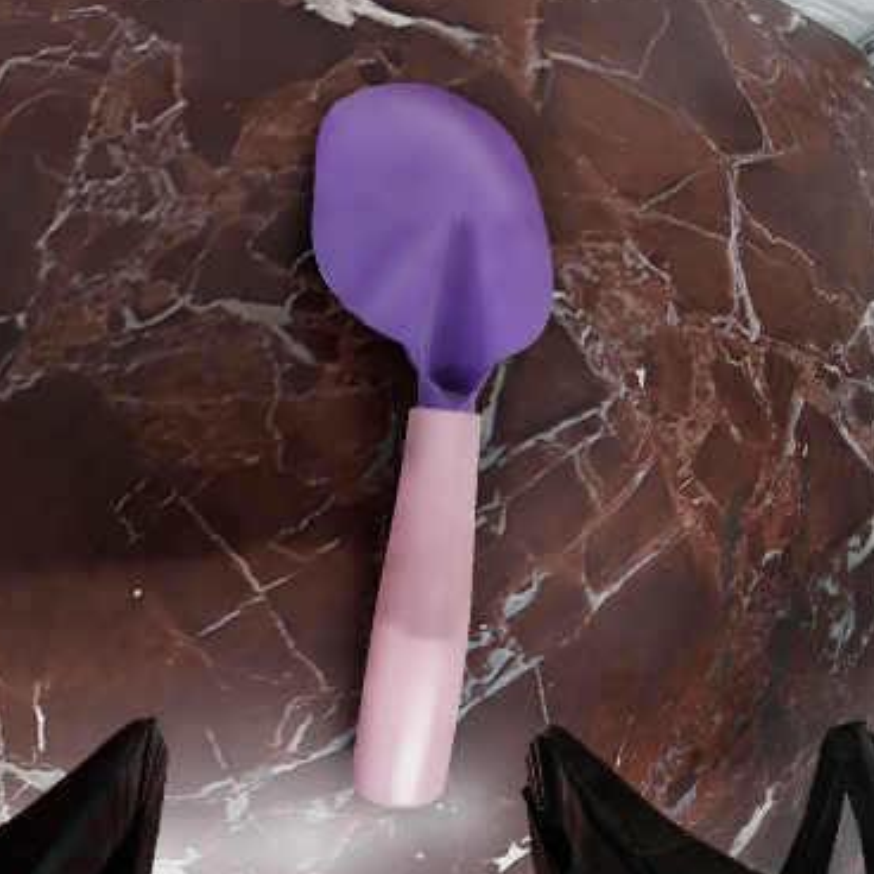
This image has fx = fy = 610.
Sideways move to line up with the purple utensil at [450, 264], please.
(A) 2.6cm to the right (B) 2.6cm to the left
(A) 2.6cm to the right
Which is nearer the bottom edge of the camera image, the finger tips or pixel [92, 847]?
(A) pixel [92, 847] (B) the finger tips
(A) pixel [92, 847]
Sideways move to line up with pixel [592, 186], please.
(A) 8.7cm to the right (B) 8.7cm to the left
(A) 8.7cm to the right
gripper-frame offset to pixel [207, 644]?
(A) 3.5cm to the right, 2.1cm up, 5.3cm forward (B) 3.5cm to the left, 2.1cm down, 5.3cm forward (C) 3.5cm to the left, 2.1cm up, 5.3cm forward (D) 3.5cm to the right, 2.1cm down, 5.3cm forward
(B) 3.5cm to the left, 2.1cm down, 5.3cm forward
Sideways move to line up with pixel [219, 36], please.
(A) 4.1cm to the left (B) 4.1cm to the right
(A) 4.1cm to the left
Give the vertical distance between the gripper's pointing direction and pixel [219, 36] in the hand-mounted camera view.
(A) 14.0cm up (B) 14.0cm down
(A) 14.0cm up
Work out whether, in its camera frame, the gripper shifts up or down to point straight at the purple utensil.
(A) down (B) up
(B) up
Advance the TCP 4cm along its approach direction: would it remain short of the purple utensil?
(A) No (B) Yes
(B) Yes
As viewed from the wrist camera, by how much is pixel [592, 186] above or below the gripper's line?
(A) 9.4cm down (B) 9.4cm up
(B) 9.4cm up
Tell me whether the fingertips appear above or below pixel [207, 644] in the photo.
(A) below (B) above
(A) below
